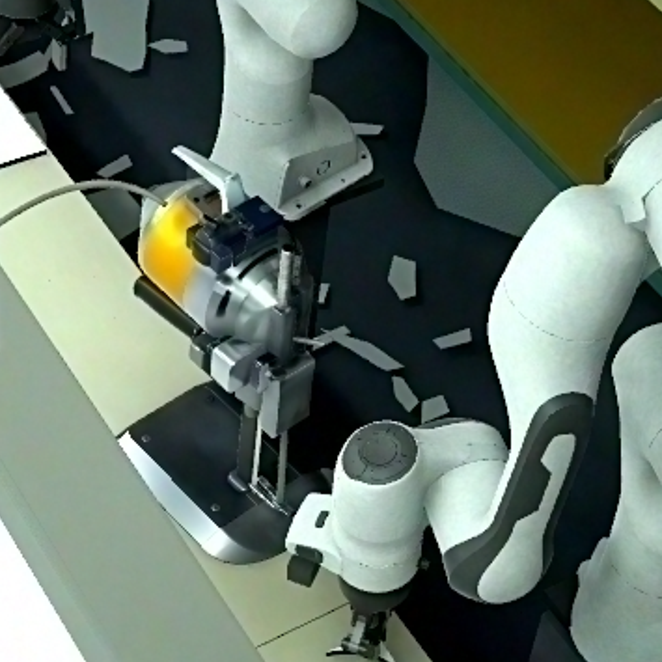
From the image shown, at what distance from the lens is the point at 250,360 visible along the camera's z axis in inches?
77.91

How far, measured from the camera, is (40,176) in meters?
2.56

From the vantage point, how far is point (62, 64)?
2.22 meters

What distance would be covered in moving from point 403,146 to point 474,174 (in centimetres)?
15.2

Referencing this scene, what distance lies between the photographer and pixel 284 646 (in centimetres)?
211.1

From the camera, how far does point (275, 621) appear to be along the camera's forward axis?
6.990 ft

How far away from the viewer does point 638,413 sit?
6.251 ft

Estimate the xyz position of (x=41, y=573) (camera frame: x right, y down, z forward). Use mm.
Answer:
(-100, 84, 683)

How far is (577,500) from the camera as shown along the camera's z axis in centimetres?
330.7

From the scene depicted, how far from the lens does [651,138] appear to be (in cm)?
166.2

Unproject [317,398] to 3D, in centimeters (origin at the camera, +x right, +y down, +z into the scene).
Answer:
(-2.3, 11.6, 340.3)

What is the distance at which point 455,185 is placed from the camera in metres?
3.83

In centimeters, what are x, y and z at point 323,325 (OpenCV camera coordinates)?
(-1.3, -1.0, 351.5)

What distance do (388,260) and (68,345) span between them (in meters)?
1.35
